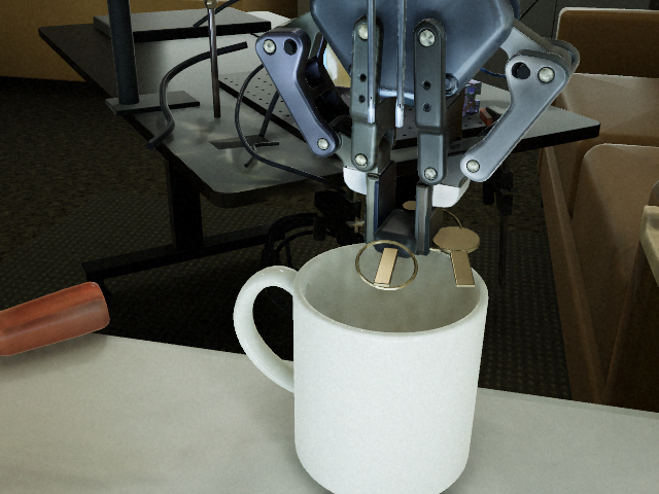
What's the depth of the red screwdriver located at x=78, y=319 in this frame? Report lengths in millimetres. Answer in a sentence.
In camera coordinates, the red screwdriver located at x=78, y=319 has a depth of 462 millimetres.

Quick check: how far is the red screwdriver located at x=78, y=319 from point x=579, y=143? Report lengths in millimetres. Answer in a sentence.
The distance of the red screwdriver located at x=78, y=319 from point x=579, y=143 is about 1611 millimetres.

How much distance separates the camera from the keys located at x=401, y=235? Report lengths in millimetres. Answer in a sentence.
From the look of it, the keys located at x=401, y=235 are 329 millimetres from the camera.

